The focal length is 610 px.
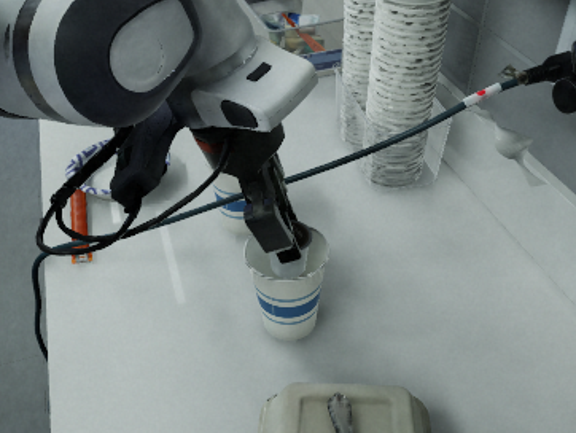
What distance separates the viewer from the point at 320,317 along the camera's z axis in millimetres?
712

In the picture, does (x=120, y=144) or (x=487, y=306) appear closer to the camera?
(x=120, y=144)

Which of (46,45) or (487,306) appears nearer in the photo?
(46,45)

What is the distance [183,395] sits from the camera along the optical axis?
0.633 m

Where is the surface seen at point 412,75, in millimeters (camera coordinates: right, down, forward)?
(154, -174, 772)

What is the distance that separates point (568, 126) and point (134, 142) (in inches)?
18.78

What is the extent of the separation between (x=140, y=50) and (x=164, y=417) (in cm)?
39.2

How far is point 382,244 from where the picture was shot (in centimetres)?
80.5

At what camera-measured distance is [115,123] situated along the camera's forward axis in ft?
1.272

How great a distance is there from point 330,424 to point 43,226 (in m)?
0.277

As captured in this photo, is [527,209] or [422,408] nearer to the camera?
[422,408]

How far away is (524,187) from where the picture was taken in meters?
0.767

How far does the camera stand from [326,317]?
28.04 inches

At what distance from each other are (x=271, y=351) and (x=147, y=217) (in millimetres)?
291

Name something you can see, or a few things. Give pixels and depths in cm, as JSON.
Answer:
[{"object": "metal spoon", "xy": [339, 408], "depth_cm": 50.8}]

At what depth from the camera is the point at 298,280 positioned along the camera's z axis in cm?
60.2

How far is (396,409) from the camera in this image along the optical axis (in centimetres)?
51.2

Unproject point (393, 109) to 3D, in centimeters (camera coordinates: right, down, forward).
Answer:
(13.7, -13.9, 80.6)
